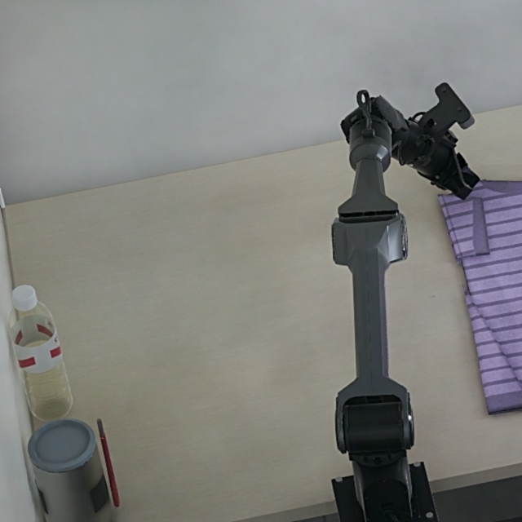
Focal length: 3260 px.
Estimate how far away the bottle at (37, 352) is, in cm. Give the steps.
True span ≈ 6.0 cm
Opposite edges: (16, 358), (60, 347)
Span in the image = √((60 − 16)² + (358 − 347)²) = 45 px
Distance from the camera = focal length × true span / span in the image = 3260 × 6.0 / 45 = 434.7 cm
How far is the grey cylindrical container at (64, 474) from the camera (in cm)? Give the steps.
True span ≈ 8.8 cm
Opposite edges: (36, 482), (102, 465)
Span in the image = √((102 − 36)² + (482 − 465)²) = 68 px
Distance from the camera = focal length × true span / span in the image = 3260 × 8.8 / 68 = 421.9 cm
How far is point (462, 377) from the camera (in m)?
4.406
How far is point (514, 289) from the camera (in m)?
4.510
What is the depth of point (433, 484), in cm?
428.2
